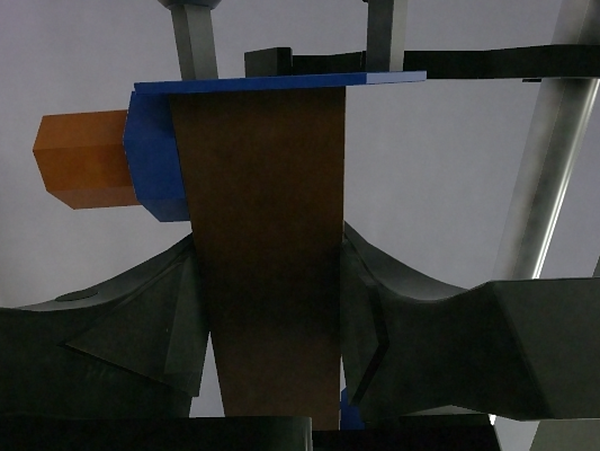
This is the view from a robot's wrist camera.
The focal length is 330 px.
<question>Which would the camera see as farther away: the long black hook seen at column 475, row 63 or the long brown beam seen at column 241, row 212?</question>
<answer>The long black hook</answer>
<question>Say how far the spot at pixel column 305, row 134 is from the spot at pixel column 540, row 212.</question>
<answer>11.3 cm</answer>
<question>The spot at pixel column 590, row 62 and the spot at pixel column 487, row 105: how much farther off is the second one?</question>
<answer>33.0 cm</answer>
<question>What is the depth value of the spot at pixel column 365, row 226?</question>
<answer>49.3 cm</answer>
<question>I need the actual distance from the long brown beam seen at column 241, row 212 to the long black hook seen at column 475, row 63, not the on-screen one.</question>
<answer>10.6 cm</answer>
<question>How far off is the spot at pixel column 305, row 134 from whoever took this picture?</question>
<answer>9.8 cm</answer>
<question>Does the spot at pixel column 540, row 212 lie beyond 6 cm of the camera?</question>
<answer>Yes</answer>
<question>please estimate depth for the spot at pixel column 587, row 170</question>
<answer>48.4 cm</answer>
